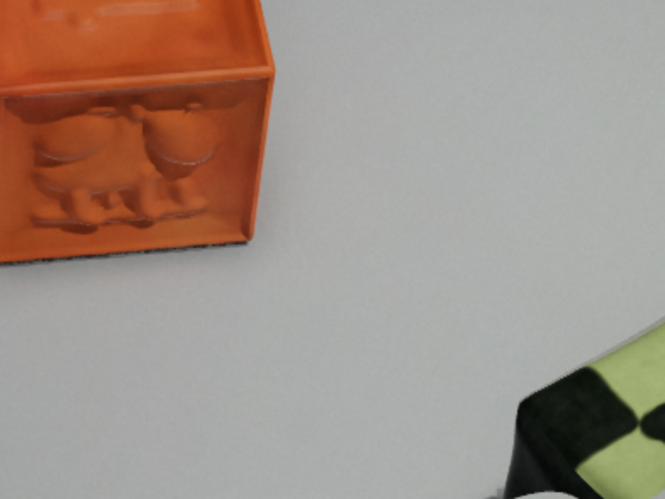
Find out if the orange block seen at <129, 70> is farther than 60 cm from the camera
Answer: yes
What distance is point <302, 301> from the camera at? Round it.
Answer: It's about 86 cm away.
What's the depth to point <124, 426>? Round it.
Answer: It's 84 cm away.
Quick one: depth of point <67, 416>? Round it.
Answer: I'd say 84 cm.
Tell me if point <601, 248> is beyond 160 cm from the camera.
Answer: no
